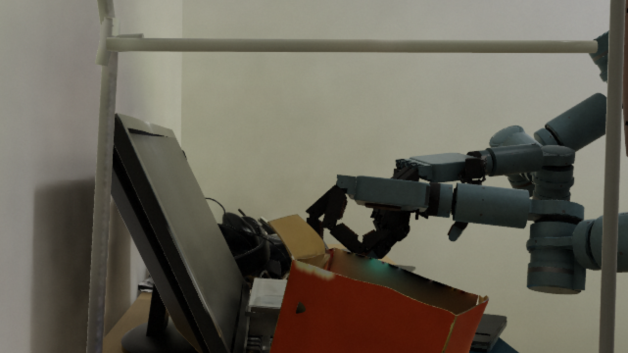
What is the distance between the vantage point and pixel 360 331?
2.249ft

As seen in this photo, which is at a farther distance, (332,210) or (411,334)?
(332,210)

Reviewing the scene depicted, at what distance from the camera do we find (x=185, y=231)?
79.4 cm

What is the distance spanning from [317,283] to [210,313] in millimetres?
109

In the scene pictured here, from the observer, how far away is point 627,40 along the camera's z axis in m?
1.120

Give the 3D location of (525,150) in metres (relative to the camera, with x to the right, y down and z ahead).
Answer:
(0.350, -0.043, 1.172)

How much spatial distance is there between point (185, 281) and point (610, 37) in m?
0.430

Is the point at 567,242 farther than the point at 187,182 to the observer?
No

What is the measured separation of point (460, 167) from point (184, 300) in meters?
0.559

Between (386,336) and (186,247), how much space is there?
231 millimetres

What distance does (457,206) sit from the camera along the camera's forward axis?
34.12 inches

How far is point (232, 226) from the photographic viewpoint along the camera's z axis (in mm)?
1326

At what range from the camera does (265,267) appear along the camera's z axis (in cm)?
124.9

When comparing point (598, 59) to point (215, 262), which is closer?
point (215, 262)

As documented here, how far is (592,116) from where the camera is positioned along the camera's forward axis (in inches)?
55.54

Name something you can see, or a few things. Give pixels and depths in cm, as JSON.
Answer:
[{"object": "blue mat", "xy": [499, 352], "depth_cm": 88.0}, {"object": "black monitor", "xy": [215, 301], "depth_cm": 77.0}, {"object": "orange cardboard box", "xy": [356, 343], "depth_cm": 68.7}]

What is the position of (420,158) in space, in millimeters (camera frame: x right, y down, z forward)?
(176, -30, 1169)

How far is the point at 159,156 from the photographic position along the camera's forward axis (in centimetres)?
86.1
